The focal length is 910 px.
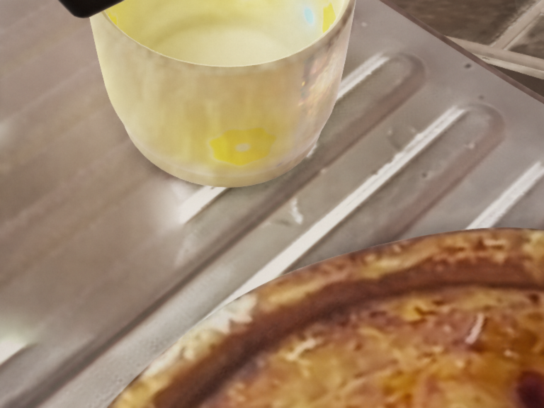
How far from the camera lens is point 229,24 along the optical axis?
0.998 ft

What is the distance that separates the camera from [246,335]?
0.805ft

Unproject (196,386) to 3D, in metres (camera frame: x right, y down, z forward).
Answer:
(-0.020, 0.047, 0.238)

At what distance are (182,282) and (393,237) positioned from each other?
2.54 inches

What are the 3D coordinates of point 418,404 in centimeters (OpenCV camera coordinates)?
(3.8, 5.2, 23.7)

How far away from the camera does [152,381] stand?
0.24 metres

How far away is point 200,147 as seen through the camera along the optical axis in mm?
256

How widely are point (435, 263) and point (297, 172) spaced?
0.06 metres

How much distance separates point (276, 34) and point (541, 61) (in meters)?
0.12

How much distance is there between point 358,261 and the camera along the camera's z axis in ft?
0.85

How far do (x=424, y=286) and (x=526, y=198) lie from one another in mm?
51

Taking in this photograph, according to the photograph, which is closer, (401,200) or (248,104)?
(248,104)

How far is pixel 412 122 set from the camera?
301mm

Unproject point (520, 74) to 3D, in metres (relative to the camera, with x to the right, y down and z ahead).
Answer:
(0.134, -0.070, 0.491)

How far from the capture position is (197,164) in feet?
0.87

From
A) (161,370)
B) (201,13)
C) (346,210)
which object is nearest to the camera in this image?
(161,370)

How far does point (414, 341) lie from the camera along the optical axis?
247 millimetres

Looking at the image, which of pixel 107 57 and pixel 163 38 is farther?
pixel 163 38

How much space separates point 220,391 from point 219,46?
0.384ft

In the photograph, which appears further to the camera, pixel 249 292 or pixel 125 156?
pixel 125 156

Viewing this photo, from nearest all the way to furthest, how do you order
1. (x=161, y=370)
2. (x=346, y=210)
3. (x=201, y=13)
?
(x=161, y=370) < (x=346, y=210) < (x=201, y=13)

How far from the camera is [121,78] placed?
0.816 ft

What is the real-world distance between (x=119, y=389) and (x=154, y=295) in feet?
0.10
